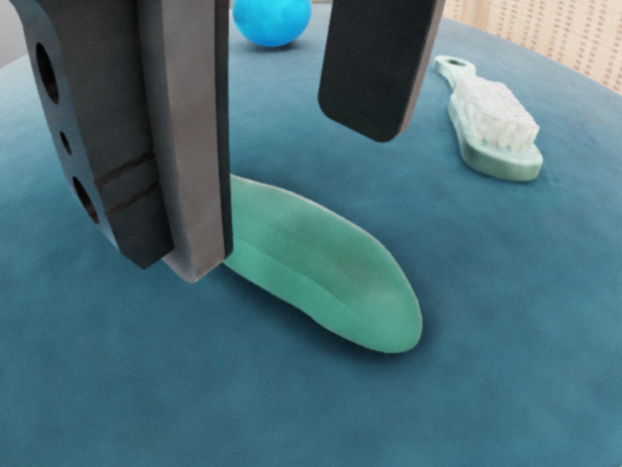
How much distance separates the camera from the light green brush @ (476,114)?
about 0.134 m

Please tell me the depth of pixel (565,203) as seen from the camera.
about 0.121 m

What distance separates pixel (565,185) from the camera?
about 0.131 m

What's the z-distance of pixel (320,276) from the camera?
about 0.072 m

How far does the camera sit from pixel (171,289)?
about 0.087 m

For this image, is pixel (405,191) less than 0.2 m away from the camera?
yes

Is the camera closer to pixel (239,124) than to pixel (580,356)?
no

